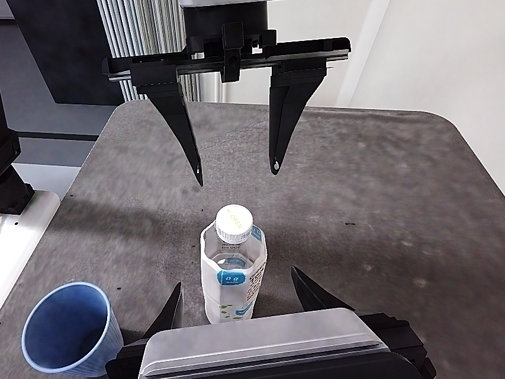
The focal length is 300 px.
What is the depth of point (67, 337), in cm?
34.3
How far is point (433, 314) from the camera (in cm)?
38.5
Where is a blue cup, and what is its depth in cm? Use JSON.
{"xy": [81, 331], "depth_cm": 36.3}
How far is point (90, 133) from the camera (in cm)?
186.3
